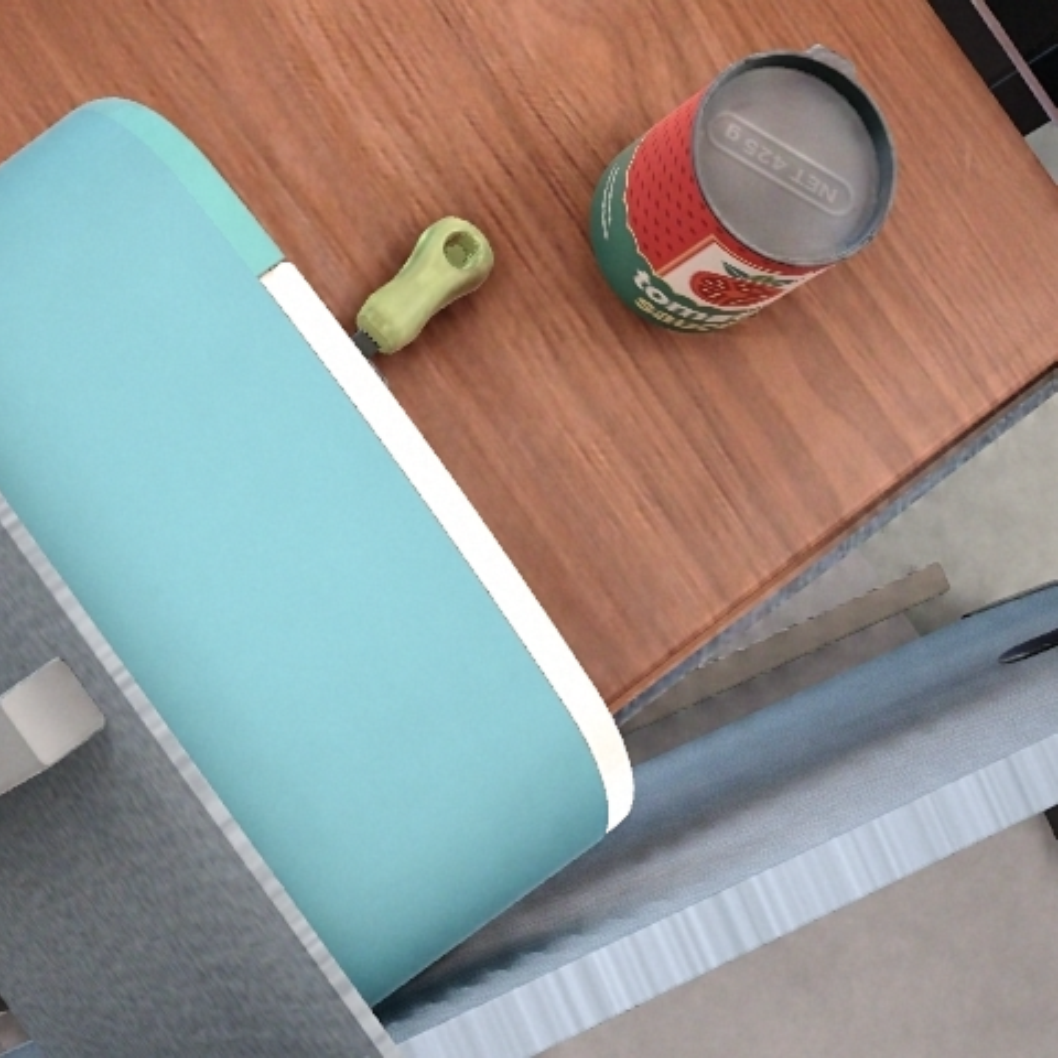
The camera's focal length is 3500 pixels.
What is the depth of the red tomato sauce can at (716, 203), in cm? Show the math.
Real size ≈ 10.0 cm
Edges: (602, 271), (878, 109)
Size in the image = sqrt((878 - 602)^2 + (271 - 109)^2) = 320 px
Depth = focal length * real size / size in the image = 3500 * 10.0 / 320 = 109.4 cm
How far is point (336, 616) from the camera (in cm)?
86.7
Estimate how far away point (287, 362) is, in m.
0.876
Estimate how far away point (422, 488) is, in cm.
88.1
